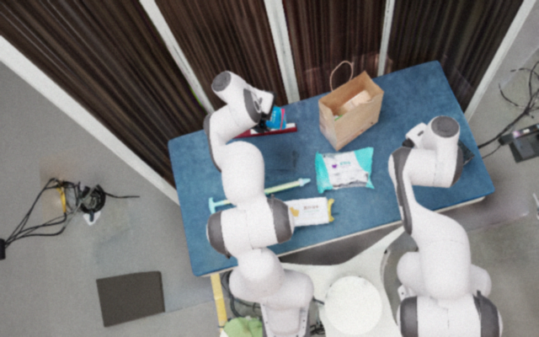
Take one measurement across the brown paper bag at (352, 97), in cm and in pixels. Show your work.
Actual size ~ 27.8 cm
Edges: (320, 128), (372, 80)
Size in pixels = sqrt((372 - 320)**2 + (128 - 80)**2) = 71 px
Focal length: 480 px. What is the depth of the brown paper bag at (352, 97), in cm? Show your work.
Depth = focal length * actual size / size in pixels = 480 * 27.8 / 71 = 187.9 cm
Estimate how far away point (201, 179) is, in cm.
198.5
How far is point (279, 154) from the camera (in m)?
1.97
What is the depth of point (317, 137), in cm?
197.2
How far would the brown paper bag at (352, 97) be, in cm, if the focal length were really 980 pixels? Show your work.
Depth = focal length * actual size / size in pixels = 980 * 27.8 / 71 = 383.7 cm
